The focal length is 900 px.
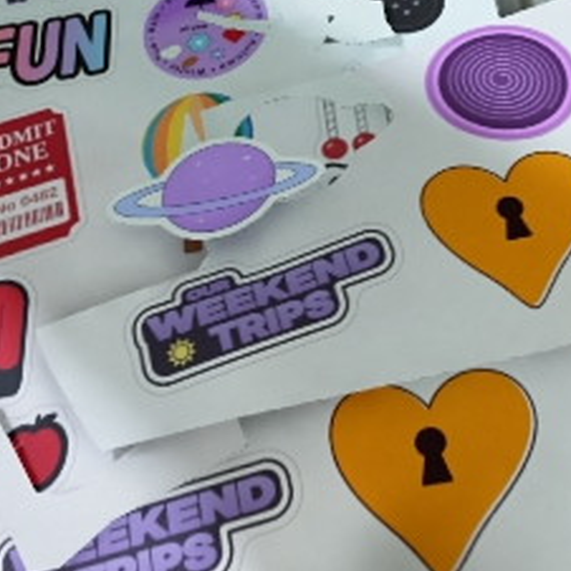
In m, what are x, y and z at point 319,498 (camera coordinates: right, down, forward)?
(0.007, 0.040, 0.180)

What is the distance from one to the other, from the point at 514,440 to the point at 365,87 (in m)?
0.096

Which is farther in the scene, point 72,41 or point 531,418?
point 72,41

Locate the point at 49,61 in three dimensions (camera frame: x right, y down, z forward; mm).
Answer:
(-66, -63, 251)

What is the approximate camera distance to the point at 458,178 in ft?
0.666

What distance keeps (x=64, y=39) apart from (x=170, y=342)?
0.347 feet

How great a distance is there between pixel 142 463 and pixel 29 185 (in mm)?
82

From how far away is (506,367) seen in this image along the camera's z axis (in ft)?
0.601

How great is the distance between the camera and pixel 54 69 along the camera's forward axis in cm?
24.9

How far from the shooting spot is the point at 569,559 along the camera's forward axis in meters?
0.164

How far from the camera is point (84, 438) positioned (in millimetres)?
199

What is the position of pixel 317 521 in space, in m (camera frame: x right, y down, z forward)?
(0.006, 0.044, 0.178)

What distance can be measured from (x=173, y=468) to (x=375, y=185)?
0.247ft

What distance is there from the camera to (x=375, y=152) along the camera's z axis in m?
0.212

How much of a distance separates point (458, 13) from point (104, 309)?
0.117 metres

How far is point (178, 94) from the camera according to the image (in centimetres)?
23.7

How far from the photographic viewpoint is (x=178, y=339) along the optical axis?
0.199m

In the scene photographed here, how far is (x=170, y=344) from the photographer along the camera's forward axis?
0.651 ft

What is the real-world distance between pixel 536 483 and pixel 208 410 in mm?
66

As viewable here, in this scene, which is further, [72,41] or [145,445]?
[72,41]
